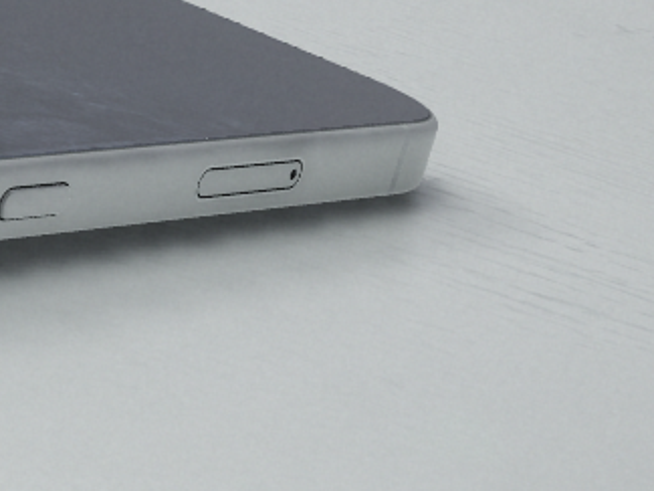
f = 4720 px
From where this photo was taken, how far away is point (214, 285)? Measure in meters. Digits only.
0.440
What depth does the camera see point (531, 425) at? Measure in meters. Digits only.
0.423
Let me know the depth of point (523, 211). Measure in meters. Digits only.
0.503
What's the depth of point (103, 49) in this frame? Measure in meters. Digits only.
0.481
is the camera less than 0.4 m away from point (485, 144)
no
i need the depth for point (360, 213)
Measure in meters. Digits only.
0.483
